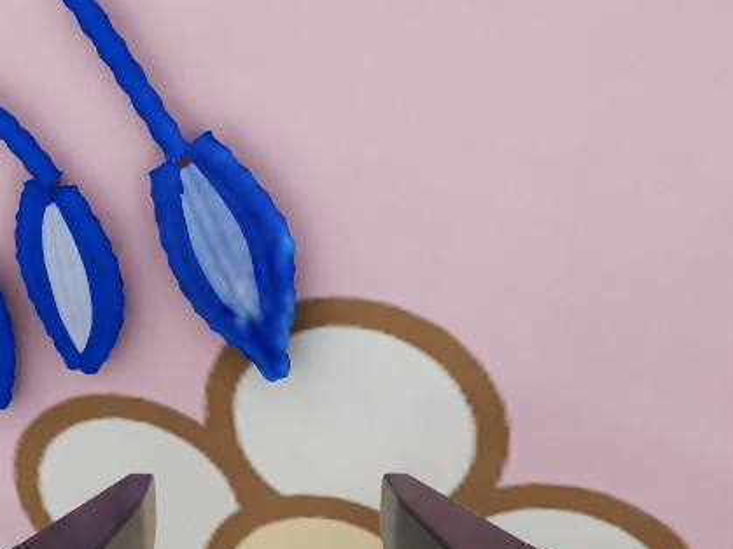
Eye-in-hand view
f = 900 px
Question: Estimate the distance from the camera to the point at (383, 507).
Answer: 145 millimetres

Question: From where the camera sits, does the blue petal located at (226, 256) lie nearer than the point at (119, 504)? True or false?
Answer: false

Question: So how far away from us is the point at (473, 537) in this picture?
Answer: 116 millimetres

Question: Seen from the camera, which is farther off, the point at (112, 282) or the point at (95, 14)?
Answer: the point at (112, 282)

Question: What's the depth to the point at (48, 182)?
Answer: 192 millimetres

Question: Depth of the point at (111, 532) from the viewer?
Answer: 112 millimetres

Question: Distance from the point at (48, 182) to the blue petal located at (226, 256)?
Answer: 43 millimetres

